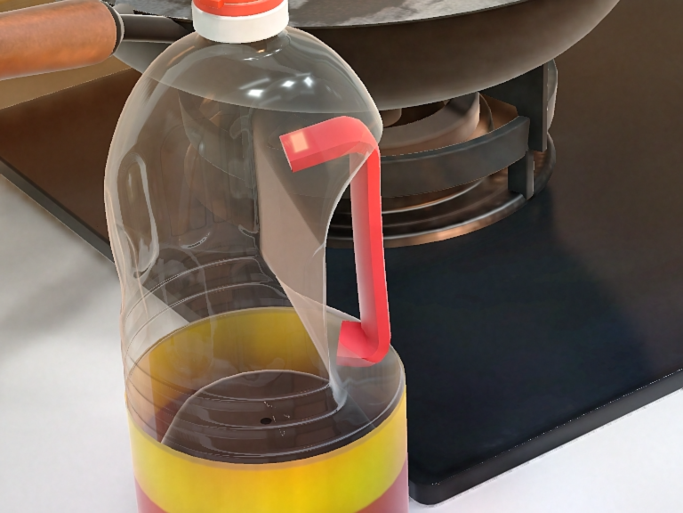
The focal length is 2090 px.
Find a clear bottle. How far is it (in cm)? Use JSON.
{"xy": [191, 175], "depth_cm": 70.3}
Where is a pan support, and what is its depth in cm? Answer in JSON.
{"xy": [538, 105], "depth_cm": 105.3}
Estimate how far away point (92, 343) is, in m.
1.005
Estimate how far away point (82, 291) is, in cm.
104.6
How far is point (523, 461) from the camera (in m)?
0.906
